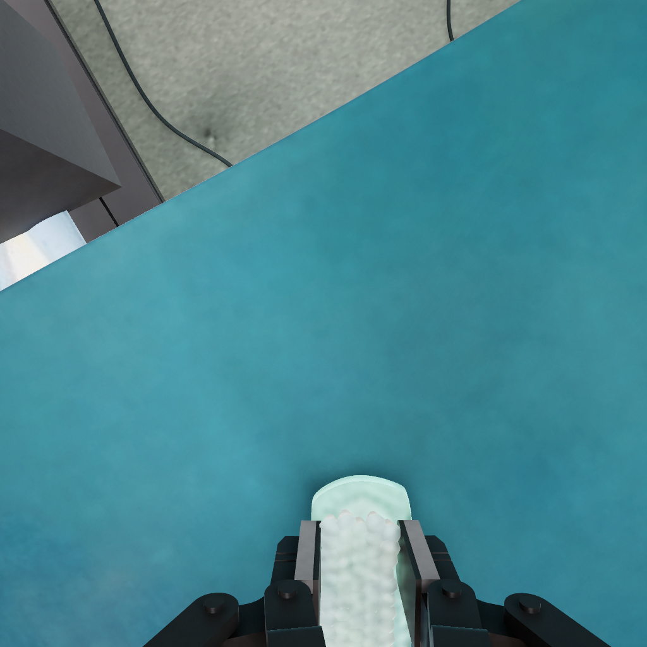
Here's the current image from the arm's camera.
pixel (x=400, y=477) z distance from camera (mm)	216
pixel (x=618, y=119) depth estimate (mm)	207
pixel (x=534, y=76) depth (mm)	206
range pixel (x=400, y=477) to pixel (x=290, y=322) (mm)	72
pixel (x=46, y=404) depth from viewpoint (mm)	213
